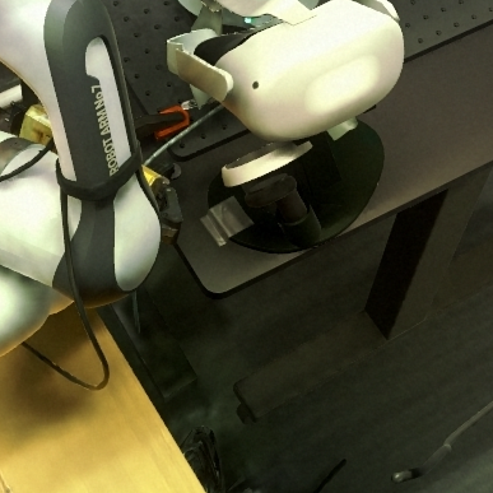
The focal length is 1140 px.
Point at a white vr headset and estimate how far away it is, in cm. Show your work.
Position in the image: (352, 32)
Opposite edges: (176, 74), (402, 33)
Size in pixels = √((402 − 176)² + (74 − 33)²) = 230 px
Physical size ≈ 21.3 cm
Distance from the camera = focal length × physical size / size in pixels = 1140 × 21.3 / 230 = 105.6 cm
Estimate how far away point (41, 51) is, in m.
0.730
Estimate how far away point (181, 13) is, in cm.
128.2
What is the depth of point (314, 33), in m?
1.003
